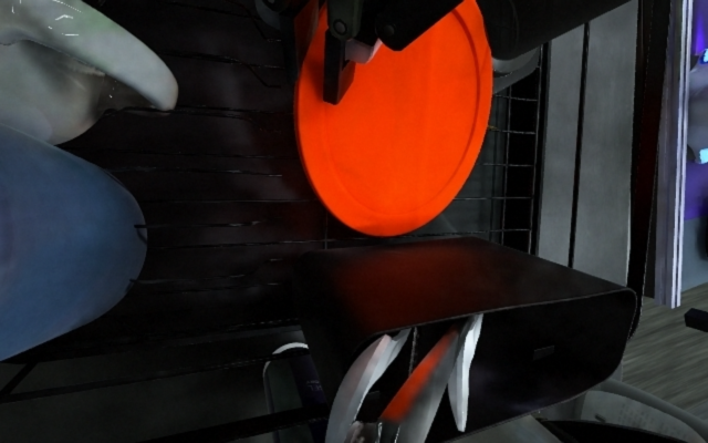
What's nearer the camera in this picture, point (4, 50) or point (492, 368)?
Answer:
point (4, 50)
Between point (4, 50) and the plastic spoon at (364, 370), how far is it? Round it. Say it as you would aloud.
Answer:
five inches
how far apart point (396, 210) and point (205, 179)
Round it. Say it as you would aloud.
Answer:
five inches
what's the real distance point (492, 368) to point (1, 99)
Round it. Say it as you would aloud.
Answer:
nine inches
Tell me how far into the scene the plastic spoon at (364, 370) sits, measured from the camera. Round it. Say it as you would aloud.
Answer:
three inches
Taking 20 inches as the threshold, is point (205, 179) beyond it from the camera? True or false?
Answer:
false
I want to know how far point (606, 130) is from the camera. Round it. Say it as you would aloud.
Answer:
fifteen inches
